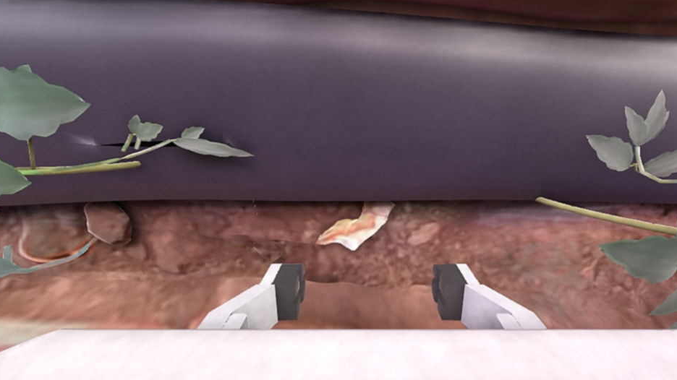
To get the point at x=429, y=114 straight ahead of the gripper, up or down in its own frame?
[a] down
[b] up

[b] up

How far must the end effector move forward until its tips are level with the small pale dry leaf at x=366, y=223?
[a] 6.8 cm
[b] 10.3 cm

[a] 6.8 cm

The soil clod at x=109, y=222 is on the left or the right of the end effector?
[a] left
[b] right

[a] left

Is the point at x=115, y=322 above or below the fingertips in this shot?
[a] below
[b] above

[a] below

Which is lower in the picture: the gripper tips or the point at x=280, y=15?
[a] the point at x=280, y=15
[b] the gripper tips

[b] the gripper tips

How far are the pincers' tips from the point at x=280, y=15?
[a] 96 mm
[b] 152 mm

[b] 152 mm

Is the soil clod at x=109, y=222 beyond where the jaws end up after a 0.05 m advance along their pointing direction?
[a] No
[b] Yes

[b] Yes

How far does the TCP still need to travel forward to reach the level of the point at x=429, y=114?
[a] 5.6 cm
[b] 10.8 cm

[a] 5.6 cm

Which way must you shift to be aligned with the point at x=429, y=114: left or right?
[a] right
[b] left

[a] right

